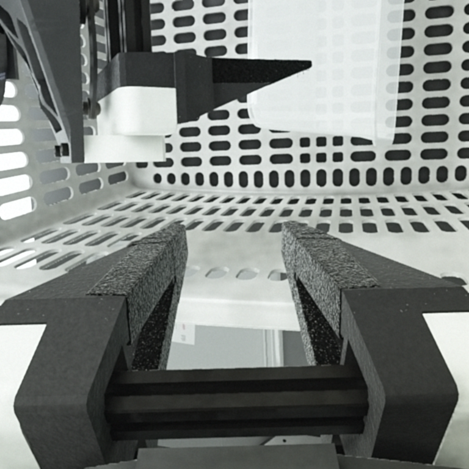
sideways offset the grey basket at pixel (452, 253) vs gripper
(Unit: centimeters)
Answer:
Approximately 11.6 cm to the right.
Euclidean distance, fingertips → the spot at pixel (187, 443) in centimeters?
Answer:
Around 41.0 cm to the spot at pixel (187, 443).
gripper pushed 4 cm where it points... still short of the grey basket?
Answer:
Yep
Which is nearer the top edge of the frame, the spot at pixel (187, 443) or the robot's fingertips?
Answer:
The robot's fingertips are closer to the top edge than the spot at pixel (187, 443).
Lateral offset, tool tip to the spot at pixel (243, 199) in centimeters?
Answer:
About 1.2 cm to the right.
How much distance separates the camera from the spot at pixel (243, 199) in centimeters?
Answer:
Maybe 44.3 cm.
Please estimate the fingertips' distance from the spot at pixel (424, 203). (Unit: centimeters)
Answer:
About 23.7 cm from the spot at pixel (424, 203).
